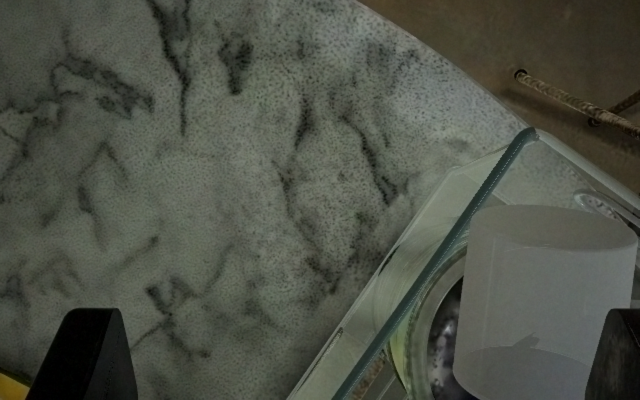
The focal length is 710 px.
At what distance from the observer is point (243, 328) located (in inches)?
13.73

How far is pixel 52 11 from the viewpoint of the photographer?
13.82 inches

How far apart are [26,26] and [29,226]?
0.326ft

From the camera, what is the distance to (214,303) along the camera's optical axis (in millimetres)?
349

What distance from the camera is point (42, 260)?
13.70 inches

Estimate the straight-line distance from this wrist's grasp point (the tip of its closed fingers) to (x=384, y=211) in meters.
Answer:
0.24

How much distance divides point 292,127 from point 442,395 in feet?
0.55

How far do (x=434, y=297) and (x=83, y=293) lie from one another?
19.8 cm

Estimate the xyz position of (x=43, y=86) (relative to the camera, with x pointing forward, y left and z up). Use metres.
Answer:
(0.350, 0.137, 0.056)

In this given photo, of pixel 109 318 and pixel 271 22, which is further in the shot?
pixel 271 22

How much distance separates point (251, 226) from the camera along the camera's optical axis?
35.0 centimetres

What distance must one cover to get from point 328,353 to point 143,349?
93 millimetres

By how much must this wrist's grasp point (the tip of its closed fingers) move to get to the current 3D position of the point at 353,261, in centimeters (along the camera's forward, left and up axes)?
(23.9, -1.1, -1.1)

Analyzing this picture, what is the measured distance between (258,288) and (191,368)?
51 millimetres

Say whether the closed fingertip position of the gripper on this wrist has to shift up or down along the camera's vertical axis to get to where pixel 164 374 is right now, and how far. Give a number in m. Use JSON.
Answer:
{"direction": "down", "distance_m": 0.067}

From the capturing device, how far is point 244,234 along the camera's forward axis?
1.148 feet

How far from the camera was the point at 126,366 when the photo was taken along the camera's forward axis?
103 mm

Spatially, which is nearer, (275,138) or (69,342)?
(69,342)

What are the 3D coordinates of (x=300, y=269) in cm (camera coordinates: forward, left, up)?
(35.0, 1.0, -3.4)

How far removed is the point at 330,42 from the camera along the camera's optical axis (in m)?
0.35

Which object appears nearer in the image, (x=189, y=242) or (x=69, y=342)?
(x=69, y=342)

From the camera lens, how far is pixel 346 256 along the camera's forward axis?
35.0 centimetres

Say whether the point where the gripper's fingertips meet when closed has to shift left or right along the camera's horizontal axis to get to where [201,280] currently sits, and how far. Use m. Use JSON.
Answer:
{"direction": "left", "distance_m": 0.065}

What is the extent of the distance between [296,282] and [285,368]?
0.04 metres

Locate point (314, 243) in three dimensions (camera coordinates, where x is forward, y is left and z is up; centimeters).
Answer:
(35.0, 0.3, -2.2)
